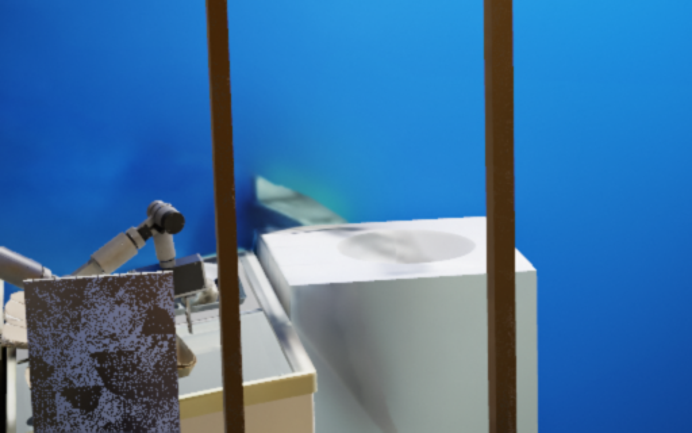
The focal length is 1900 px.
Tell me if the point at column 448, row 89 is nearer to the camera than 900 centimetres. Reply YES or NO.
Answer: YES.
Depth estimate for the point at column 665, row 264, please.
Answer: About 555 centimetres.
Quick one: the point at column 193, row 402 or the point at column 316, row 111, which is farther out from the camera?
Answer: The point at column 316, row 111.
Straight-line distance, the point at column 622, row 390 to the point at column 268, row 288?
Answer: About 126 centimetres.
Tell me how far into the scene the point at column 622, row 390 sits, measured from the camera.
Answer: About 561 centimetres.
How far off is the point at column 556, row 110 from whoever took this picture?
Answer: About 540 centimetres.
